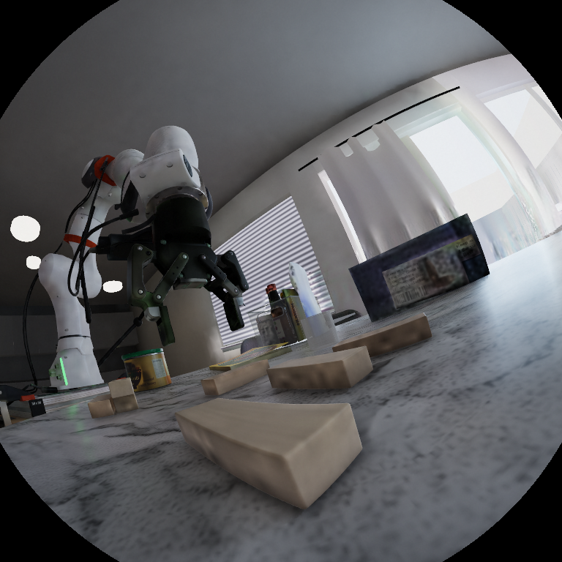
**For this image, determine the depth of the dark blue open box at pixel (442,274).
a) 50.3 cm b) 21.8 cm c) 33.1 cm**
c

**For this image, determine the depth of the wooden block at pixel (287,458).
a) 3.1 cm b) 1.5 cm**
a

**For this image, determine the depth of the tub at pixel (145,370).
a) 15.0 cm b) 66.2 cm c) 139.1 cm d) 31.5 cm**
d

**For this image, determine the depth of pixel (205,270).
a) 16.0 cm b) 24.8 cm**
b

**For this image, determine the depth of pixel (505,342).
a) 5.6 cm b) 3.6 cm**
a

